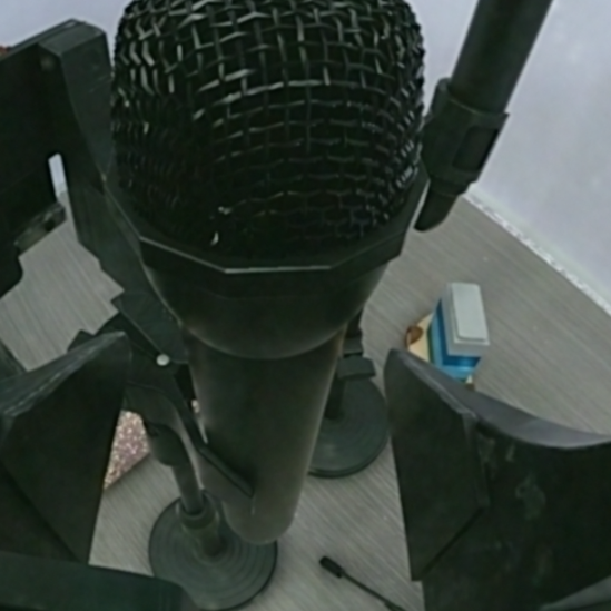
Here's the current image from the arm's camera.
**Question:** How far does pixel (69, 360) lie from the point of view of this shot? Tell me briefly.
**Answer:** Maybe 4.3 in.

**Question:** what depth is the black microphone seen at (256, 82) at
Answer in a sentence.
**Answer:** It's about 2.1 in away.

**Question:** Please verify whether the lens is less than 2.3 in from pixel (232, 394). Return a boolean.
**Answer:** False

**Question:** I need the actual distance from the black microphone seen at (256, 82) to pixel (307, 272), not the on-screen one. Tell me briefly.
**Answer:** Best guess: 1.0 in.

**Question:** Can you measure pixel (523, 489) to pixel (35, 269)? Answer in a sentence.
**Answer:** They're about 24.7 in apart.

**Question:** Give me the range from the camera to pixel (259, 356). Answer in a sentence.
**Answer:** The camera is 3.6 in from pixel (259, 356).

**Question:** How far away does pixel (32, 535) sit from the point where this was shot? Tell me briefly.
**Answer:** Depth: 3.4 in.

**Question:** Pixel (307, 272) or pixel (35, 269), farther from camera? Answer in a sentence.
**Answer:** Pixel (35, 269) is further away.

